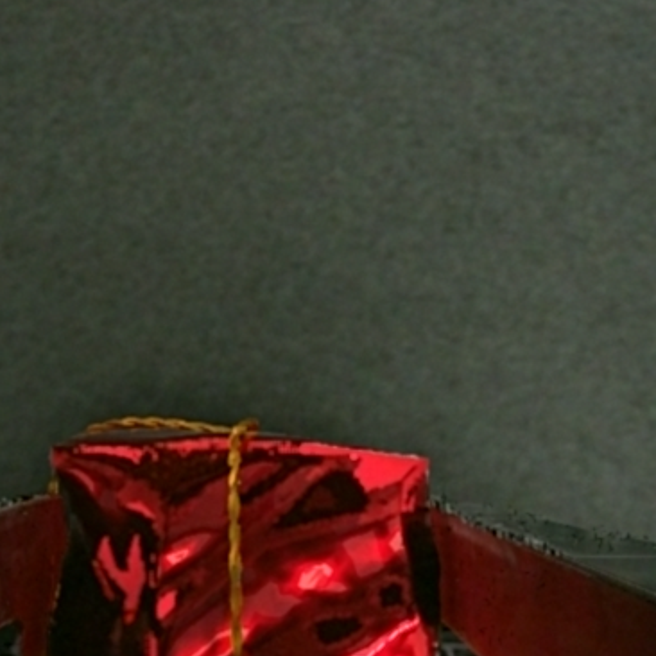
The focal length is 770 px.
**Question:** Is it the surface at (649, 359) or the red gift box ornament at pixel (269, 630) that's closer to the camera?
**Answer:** the red gift box ornament at pixel (269, 630)

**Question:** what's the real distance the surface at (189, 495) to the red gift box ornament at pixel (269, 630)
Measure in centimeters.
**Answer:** 1.3 centimeters

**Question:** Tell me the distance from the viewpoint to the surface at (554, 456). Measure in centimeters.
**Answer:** 10.4 centimeters

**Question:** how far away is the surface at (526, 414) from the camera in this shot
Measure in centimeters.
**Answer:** 10.6 centimeters

